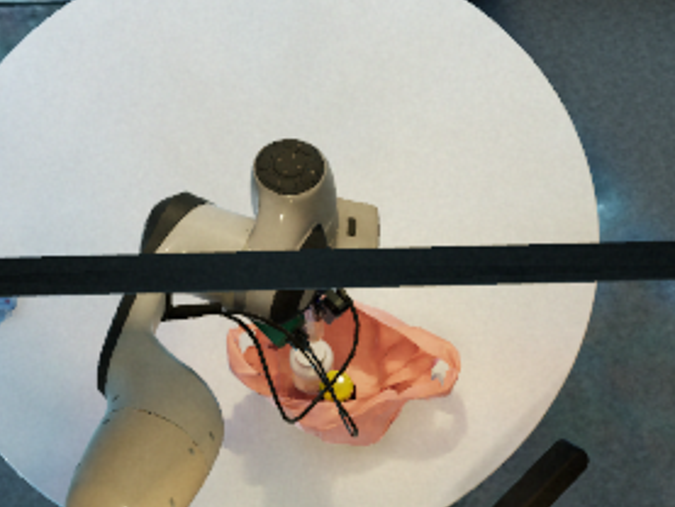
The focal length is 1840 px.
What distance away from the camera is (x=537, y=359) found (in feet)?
7.924

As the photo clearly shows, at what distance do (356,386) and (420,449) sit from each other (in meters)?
0.119

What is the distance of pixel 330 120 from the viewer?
8.399 ft

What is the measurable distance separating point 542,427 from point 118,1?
4.245ft

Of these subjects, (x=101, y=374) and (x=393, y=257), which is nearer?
(x=393, y=257)

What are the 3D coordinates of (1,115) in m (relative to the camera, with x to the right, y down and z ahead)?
(-0.469, -0.192, 2.577)

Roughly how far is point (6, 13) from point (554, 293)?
178.2 cm

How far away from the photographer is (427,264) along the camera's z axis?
887mm

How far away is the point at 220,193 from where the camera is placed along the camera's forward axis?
99.26 inches

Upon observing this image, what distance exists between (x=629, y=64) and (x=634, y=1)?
149mm

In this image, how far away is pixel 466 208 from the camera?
2502mm

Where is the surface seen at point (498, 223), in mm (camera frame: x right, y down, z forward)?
(218, -41, 2493)

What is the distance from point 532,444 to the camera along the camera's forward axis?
347.1 cm

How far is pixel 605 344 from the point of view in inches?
139.52

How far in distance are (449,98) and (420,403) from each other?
448 mm

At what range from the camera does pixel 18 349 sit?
2.441 m

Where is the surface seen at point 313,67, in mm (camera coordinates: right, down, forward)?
(-34, -262, 2594)

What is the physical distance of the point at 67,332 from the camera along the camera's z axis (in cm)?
244.8

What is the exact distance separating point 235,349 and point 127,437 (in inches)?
25.09
